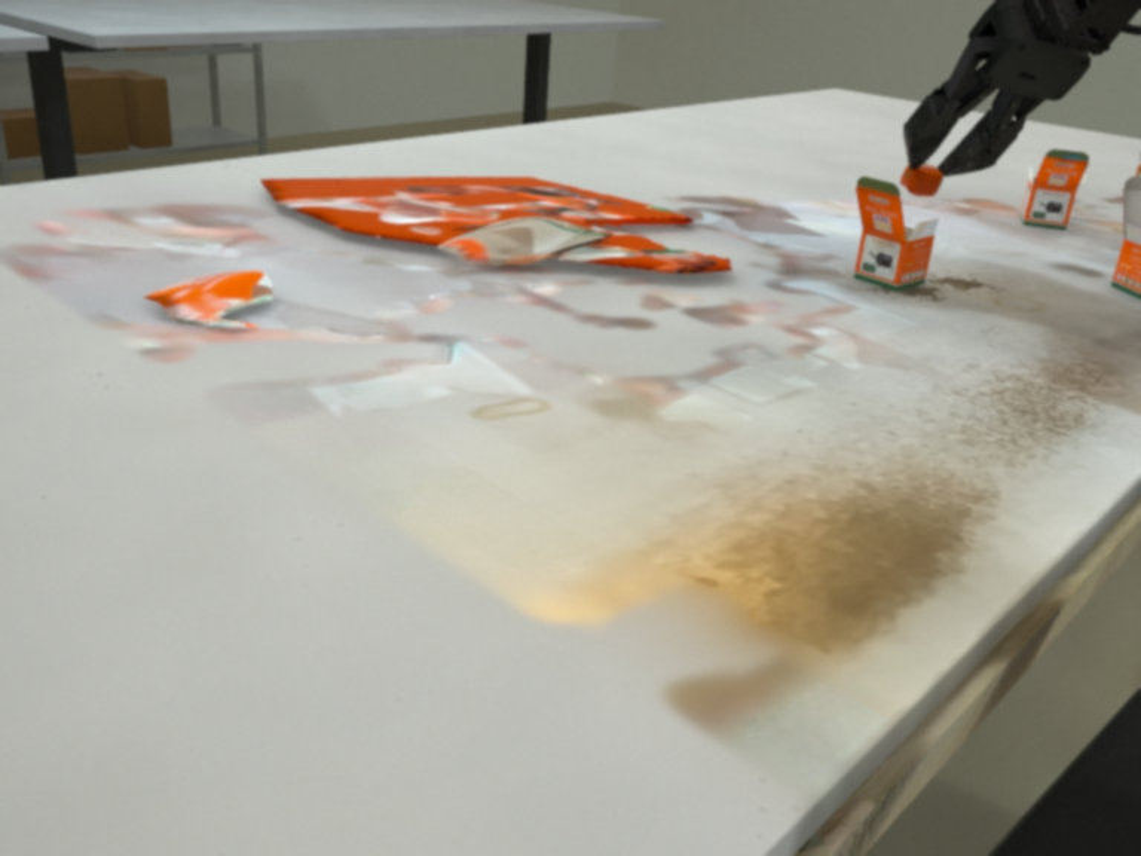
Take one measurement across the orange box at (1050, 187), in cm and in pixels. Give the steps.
Physical size ≈ 5.3 cm
Edge pixels: (1028, 183), (1075, 193)
Apparent size = sqrt((1075 - 1028)^2 + (193 - 183)^2) = 48 px
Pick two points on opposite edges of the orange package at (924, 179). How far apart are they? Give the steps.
Physical size ≈ 3.8 cm
Edge pixels: (900, 179), (943, 179)
Apparent size = 943 - 900 = 43 px
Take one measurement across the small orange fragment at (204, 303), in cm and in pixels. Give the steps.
Physical size ≈ 8.1 cm
Edge pixels: (163, 307), (271, 297)
Apparent size = sqrt((271 - 163)^2 + (307 - 297)^2) = 108 px
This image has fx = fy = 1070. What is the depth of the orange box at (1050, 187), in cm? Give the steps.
Distance from the camera = focal length * physical size / apparent size = 1070 * 5.3 / 48 = 118.1 cm
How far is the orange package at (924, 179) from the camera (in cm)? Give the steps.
Distance from the camera = focal length * physical size / apparent size = 1070 * 3.8 / 43 = 94.6 cm
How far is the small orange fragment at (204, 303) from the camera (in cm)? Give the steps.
Distance from the camera = focal length * physical size / apparent size = 1070 * 8.1 / 108 = 80.2 cm
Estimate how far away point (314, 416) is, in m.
0.67
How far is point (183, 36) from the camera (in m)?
2.45
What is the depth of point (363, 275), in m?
0.94
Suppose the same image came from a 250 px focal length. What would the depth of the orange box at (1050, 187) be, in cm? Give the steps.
Distance from the camera = focal length * physical size / apparent size = 250 * 5.3 / 48 = 27.6 cm
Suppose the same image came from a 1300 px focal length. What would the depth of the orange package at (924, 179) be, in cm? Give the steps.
Distance from the camera = focal length * physical size / apparent size = 1300 * 3.8 / 43 = 114.9 cm
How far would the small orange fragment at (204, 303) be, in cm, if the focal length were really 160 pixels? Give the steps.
Distance from the camera = focal length * physical size / apparent size = 160 * 8.1 / 108 = 12.0 cm
